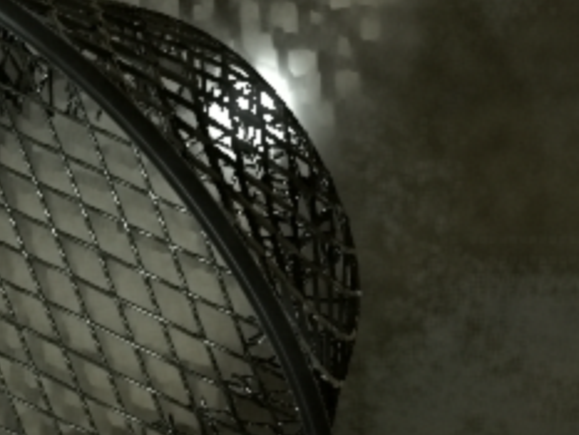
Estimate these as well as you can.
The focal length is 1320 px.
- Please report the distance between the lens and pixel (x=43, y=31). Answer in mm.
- 158 mm
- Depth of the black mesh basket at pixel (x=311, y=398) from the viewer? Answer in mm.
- 161 mm
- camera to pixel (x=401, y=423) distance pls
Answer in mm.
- 316 mm
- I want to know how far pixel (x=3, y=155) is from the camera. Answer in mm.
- 320 mm
